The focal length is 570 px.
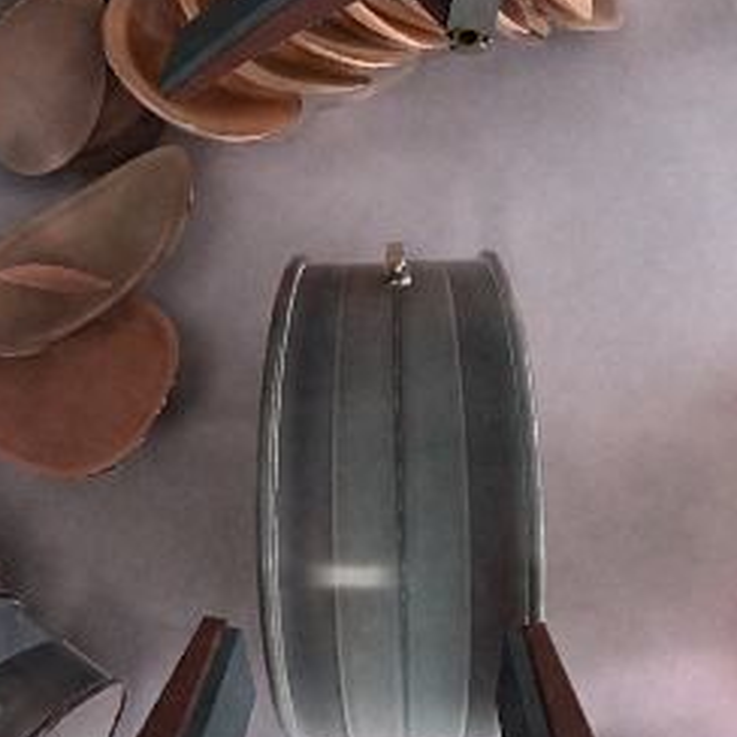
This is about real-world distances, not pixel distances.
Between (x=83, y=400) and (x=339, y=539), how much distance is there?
17.1 cm

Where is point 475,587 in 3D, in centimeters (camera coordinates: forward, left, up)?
(11.7, -2.2, -4.9)

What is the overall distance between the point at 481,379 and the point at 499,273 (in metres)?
0.03

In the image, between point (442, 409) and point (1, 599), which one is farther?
point (1, 599)

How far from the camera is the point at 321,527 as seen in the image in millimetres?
121

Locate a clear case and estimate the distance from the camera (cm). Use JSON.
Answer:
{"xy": [466, 511], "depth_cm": 11.9}

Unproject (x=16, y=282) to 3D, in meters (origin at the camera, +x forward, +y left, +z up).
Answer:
(0.240, 0.174, 0.035)

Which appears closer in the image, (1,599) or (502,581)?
(502,581)

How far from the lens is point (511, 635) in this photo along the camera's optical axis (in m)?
0.09

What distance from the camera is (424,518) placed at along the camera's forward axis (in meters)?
0.12

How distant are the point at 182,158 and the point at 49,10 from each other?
0.12 meters

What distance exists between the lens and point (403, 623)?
0.386 ft

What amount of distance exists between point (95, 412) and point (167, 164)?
0.12m

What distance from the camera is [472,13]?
0.09 metres

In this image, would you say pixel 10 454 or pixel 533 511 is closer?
pixel 533 511

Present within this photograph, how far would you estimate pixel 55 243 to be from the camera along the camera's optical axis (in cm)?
25.4

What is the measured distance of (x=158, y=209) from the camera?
241 millimetres

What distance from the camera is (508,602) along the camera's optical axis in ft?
0.38
